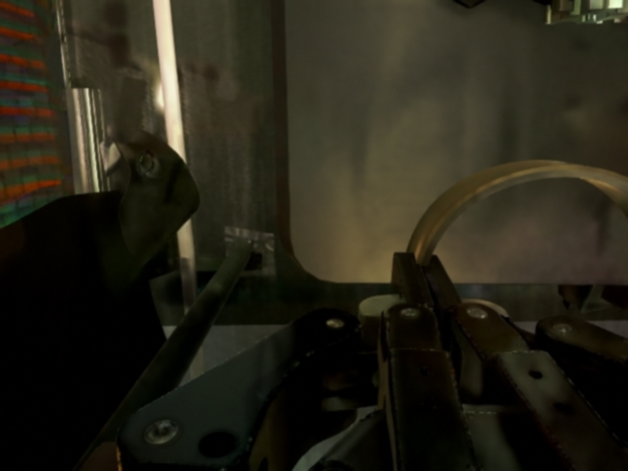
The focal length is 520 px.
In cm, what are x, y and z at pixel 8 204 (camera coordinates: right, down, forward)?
(-46.6, -4.7, 78.9)

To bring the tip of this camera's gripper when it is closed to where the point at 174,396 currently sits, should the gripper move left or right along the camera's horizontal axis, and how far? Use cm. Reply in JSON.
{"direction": "left", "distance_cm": 5.7}

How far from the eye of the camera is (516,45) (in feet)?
0.790

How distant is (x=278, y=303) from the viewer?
1157 millimetres

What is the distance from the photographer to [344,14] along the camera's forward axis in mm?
239

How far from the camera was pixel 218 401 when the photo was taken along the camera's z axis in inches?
3.65

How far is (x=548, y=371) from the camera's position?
0.096m

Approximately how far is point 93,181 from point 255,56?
1.335 ft

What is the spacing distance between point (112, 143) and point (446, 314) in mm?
1003

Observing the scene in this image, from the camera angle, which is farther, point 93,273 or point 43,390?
point 93,273

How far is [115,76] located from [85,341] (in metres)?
0.551

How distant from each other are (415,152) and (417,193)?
20 mm

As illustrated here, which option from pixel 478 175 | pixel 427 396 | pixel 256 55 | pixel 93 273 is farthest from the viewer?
pixel 256 55

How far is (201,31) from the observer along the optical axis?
103.9cm

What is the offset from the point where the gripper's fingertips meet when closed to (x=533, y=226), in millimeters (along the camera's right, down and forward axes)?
(78, -20, 88)

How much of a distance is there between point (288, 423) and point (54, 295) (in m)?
0.784

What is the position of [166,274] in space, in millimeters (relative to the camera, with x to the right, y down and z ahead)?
(-324, 85, 1134)

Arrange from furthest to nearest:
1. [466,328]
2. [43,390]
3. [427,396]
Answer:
[43,390]
[466,328]
[427,396]

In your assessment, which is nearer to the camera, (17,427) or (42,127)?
(17,427)

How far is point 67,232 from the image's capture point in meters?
0.889

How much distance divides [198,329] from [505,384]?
600 mm

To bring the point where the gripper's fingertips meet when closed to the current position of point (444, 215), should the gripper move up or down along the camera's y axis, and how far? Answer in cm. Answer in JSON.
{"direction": "up", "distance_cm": 2.1}

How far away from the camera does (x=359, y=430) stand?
3.57 inches

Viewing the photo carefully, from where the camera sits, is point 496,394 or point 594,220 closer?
point 496,394

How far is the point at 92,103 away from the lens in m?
1.004

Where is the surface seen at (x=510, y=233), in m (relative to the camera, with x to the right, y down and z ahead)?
(0.099, -0.001, 0.259)

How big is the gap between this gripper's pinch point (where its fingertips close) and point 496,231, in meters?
0.108
